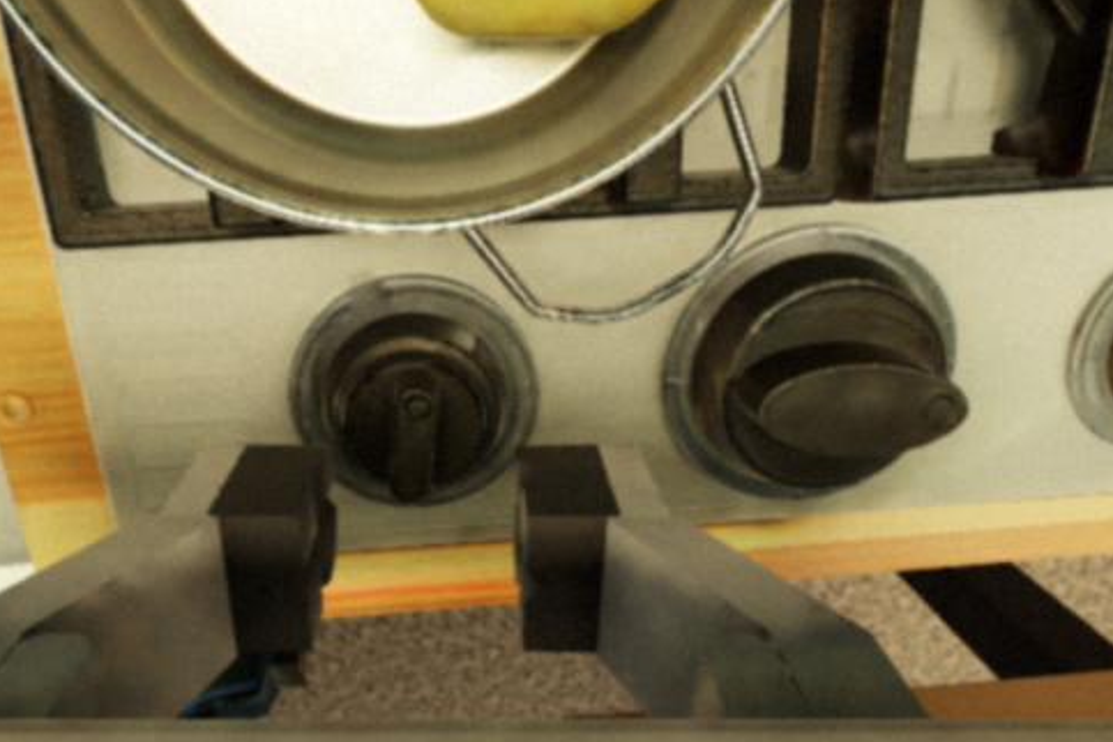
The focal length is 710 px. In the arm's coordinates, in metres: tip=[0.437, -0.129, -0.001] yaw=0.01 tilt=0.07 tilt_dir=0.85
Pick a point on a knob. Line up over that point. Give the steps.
Knob: pixel (383, 422)
Where the gripper would land: (427, 397)
Error right in the image ≈ -0.008 m
Error up in the image ≈ -0.009 m
Image right, in the arm's axes = (cos(yaw), sin(yaw)) = (cos(0.01), sin(0.01)) = (1.000, 0.010)
Image up, in the arm's axes = (-sin(yaw), cos(yaw)) = (-0.010, 1.000)
Move = error right × image right + error up × image up = -0.008 × (1.000, 0.010) + (-0.009) × (-0.010, 1.000) = (-0.008, -0.009) m
New position = tip + move = (0.437, -0.129) + (-0.008, -0.009) = (0.429, -0.138) m
Distance to move = √((-0.008)² + (-0.009)²) = 0.012 m
Lined up before the move (within 0.02 m)? 0.012 < 0.02, so yes
